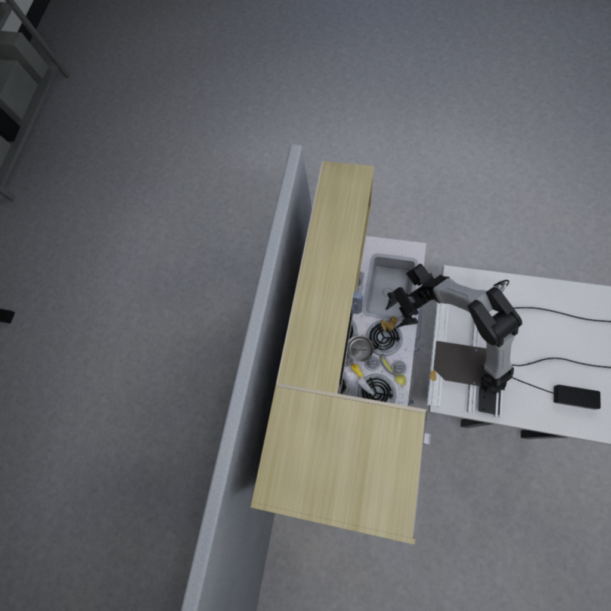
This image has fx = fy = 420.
| the silver metal pot at pixel (360, 344) z distance from camera (cm) | 155 |
| point (251, 422) depth (cm) | 123 |
| closer one (point (604, 568), point (580, 341)) | point (580, 341) |
| more distant of point (295, 374) / point (496, 193) | point (496, 193) |
| camera proximity point (167, 421) vs point (456, 565) | point (456, 565) |
| distance from point (456, 565) to point (251, 422) (cm) | 127 |
| straight-line distance point (580, 341) to the silver metal pot at pixel (360, 344) (cm) | 75 |
